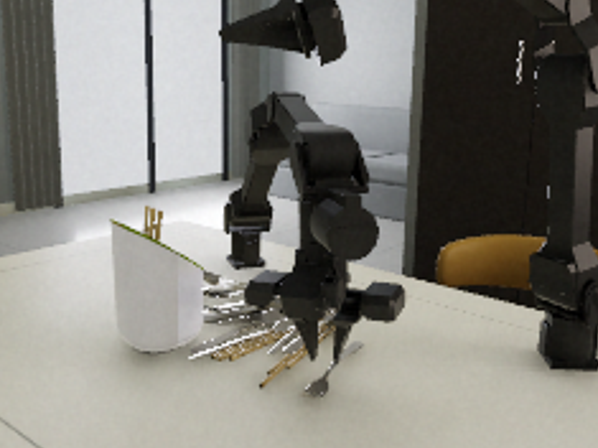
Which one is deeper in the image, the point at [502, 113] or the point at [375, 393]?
The point at [502, 113].

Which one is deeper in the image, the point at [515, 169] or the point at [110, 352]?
The point at [515, 169].

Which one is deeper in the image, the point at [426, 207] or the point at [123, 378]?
The point at [426, 207].

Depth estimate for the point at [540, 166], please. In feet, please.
6.7 ft.

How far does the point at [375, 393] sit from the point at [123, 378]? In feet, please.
1.0 ft.

